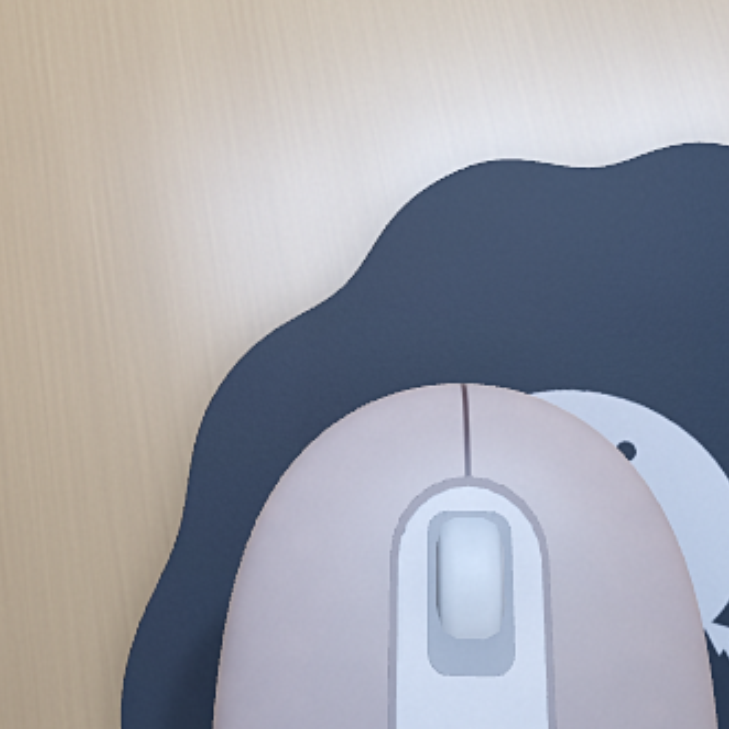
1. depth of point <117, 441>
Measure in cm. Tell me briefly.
The estimated depth of point <117, 441> from the camera is 19.3 centimeters.
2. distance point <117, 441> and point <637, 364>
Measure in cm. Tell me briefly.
The actual distance between point <117, 441> and point <637, 364> is close to 11.0 centimeters.
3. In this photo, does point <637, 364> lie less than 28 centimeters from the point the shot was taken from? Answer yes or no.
Yes
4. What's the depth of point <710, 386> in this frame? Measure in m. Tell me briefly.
Point <710, 386> sits 0.185 meters from the camera.
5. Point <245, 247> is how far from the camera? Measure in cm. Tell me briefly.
The camera sees point <245, 247> at a depth of 19.8 centimeters.
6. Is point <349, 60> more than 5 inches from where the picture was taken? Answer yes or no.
Yes
